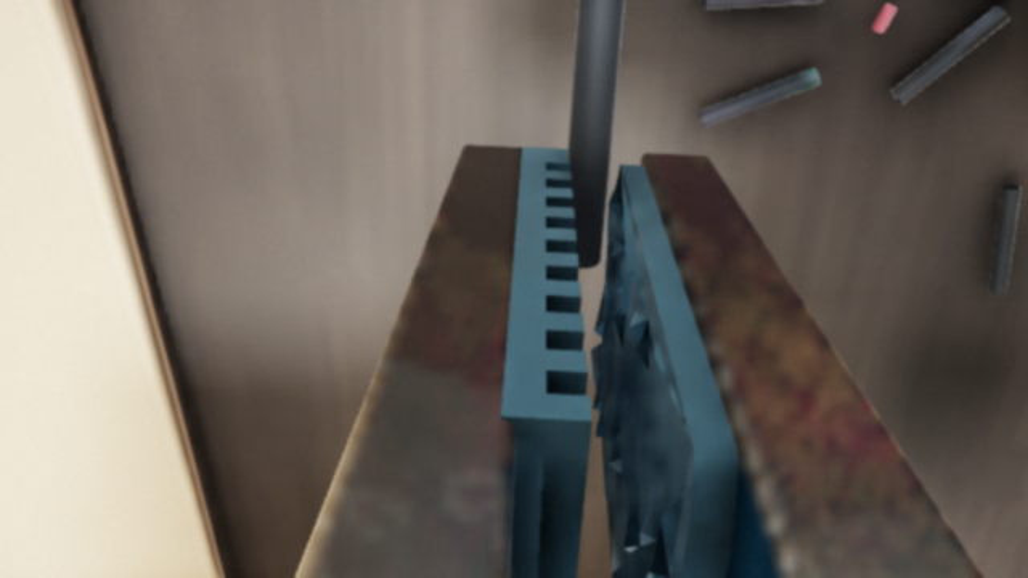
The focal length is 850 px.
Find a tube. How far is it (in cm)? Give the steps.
Pixel: (805, 81)
Opposite edges: (700, 119), (819, 75)
Size in pixels = √((819 − 700)² + (119 − 75)²) = 127 px
Physical size ≈ 2.3 cm
Depth = focal length × physical size ÷ size in pixels = 850 × 2.3 ÷ 127 = 15.4 cm
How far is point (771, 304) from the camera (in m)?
0.05
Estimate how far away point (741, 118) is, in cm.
17.2
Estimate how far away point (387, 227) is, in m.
0.18
